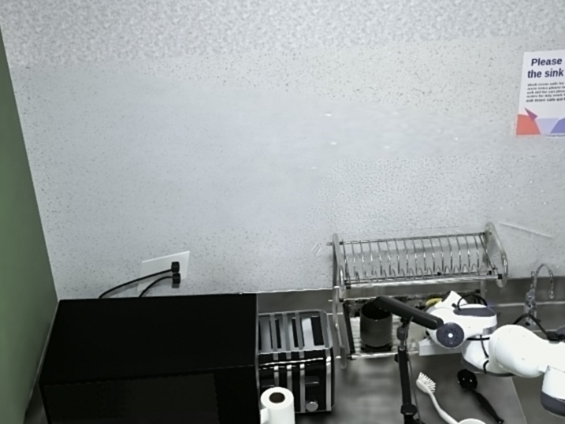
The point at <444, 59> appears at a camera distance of 2.75 m.
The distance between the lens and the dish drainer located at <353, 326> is 3.03 m.
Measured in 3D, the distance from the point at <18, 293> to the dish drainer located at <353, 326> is 1.02 m.
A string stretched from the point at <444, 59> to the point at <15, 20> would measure 1.17 m.
